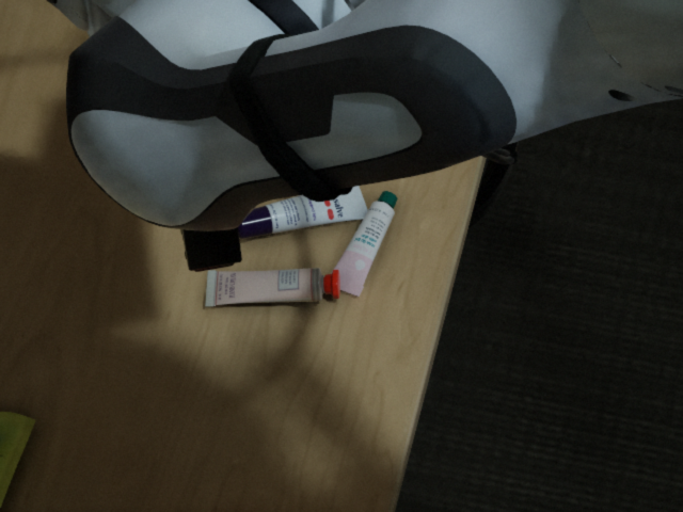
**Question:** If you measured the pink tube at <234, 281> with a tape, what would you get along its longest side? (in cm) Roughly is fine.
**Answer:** About 7 centimetres.

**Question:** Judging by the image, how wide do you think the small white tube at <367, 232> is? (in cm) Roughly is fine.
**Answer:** About 2 centimetres.

